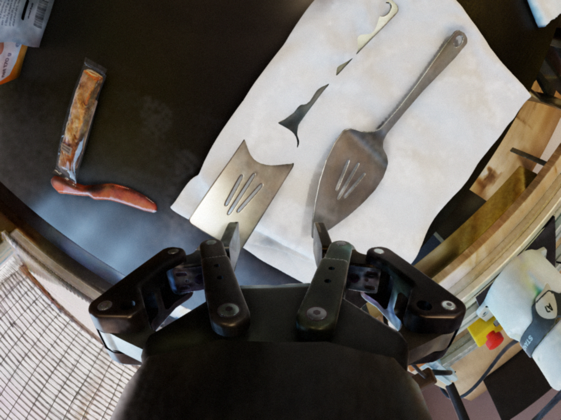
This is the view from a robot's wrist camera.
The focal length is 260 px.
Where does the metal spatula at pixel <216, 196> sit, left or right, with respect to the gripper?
The metal spatula at pixel <216, 196>? left.
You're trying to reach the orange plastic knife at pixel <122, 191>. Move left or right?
The answer is left.
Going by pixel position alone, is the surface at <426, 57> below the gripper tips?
No.
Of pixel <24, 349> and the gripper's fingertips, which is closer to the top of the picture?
The gripper's fingertips are closer to the top edge than pixel <24, 349>.
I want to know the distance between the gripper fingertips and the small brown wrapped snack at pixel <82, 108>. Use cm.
The small brown wrapped snack at pixel <82, 108> is 25 centimetres away.
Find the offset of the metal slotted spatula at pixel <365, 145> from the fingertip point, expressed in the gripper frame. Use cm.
8 centimetres right, 6 centimetres up and 8 centimetres forward from the fingertips.
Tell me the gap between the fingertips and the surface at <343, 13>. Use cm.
approx 19 centimetres
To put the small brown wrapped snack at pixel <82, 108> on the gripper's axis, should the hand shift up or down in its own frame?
In the gripper's own frame, pointing straight at the small brown wrapped snack at pixel <82, 108> requires the gripper to move up.
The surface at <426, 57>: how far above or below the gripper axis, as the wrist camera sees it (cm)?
Target offset 16 centimetres up.
